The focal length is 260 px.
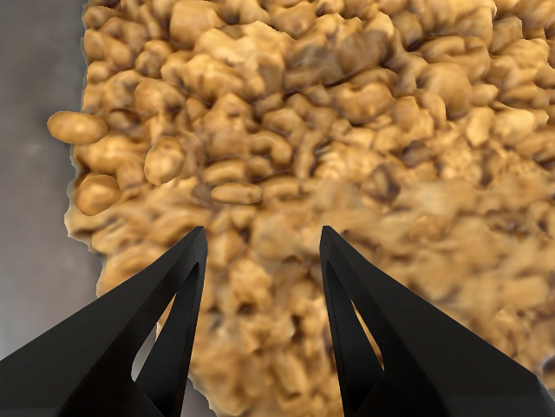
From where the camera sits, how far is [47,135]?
18.0cm

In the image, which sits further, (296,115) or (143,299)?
(296,115)

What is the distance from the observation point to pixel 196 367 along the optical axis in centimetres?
16.0

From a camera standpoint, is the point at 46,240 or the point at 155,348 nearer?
the point at 155,348

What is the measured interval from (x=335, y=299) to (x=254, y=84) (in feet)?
0.521

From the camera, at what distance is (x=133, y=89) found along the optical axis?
197 millimetres

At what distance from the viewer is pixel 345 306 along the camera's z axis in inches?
3.82

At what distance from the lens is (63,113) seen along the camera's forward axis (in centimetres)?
17.3

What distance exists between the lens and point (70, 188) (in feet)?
0.590

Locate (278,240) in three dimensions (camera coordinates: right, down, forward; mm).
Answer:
(1, 21, 175)

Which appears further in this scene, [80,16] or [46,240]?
[80,16]

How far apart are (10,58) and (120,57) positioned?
6.5 centimetres

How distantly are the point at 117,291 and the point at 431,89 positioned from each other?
228 millimetres

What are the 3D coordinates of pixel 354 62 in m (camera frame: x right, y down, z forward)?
(0.058, -0.109, 0.195)

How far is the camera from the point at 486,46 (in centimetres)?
20.1

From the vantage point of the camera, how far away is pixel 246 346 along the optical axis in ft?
0.531

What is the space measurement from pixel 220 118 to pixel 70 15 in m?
0.144
